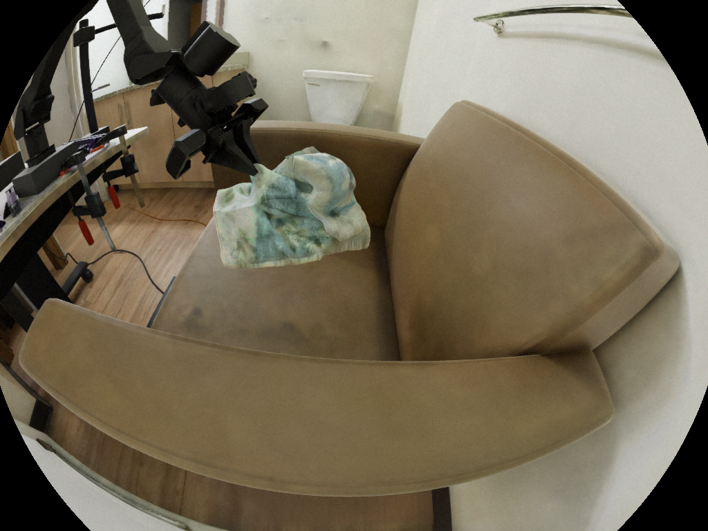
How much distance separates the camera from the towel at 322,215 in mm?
358
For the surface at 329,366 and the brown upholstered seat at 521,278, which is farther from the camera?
brown upholstered seat at 521,278
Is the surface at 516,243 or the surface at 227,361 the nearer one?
surface at 227,361
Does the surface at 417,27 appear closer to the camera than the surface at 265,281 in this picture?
No.
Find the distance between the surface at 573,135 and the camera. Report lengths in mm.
288
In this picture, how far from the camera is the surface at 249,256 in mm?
341
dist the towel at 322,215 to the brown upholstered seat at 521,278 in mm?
267
